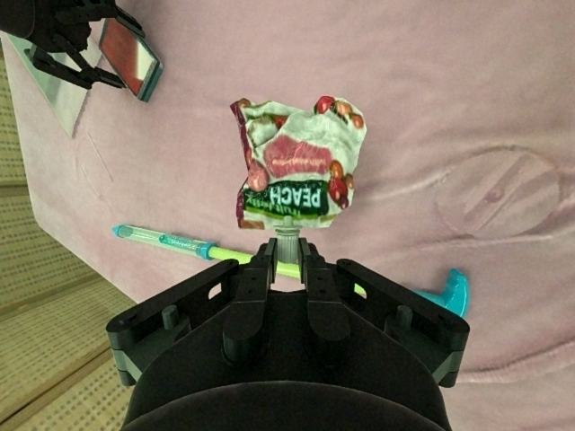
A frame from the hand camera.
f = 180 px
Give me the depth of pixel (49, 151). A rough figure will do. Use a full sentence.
The photo places pixel (49, 151) at a depth of 0.49 m.
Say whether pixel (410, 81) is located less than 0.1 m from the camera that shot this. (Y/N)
N
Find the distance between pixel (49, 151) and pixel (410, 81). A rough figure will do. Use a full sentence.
The straight-line distance between pixel (49, 151) and pixel (410, 81) is 0.85 m.
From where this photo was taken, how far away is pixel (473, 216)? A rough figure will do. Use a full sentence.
Pixel (473, 216) lies at roughly 0.19 m from the camera.
